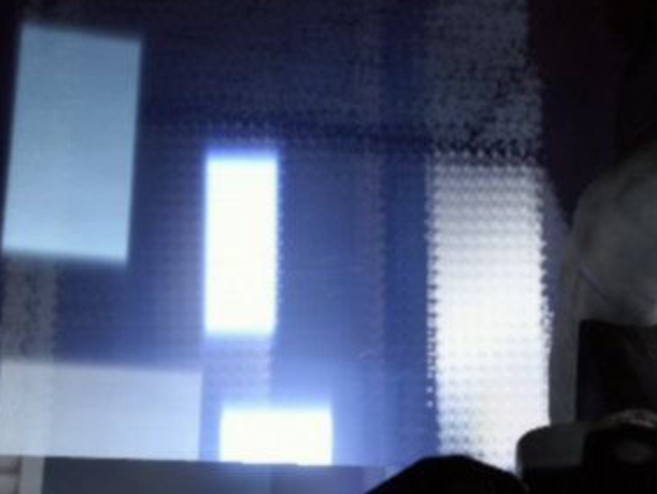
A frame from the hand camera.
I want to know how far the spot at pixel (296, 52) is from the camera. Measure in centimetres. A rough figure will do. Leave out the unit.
17

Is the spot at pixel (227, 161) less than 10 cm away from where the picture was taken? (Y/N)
N

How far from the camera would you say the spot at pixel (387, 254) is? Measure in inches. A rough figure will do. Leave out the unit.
10

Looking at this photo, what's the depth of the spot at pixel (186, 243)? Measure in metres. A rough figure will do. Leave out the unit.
0.25

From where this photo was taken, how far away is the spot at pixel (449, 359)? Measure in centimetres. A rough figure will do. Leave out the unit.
35

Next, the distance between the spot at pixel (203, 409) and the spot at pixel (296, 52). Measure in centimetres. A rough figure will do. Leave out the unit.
26

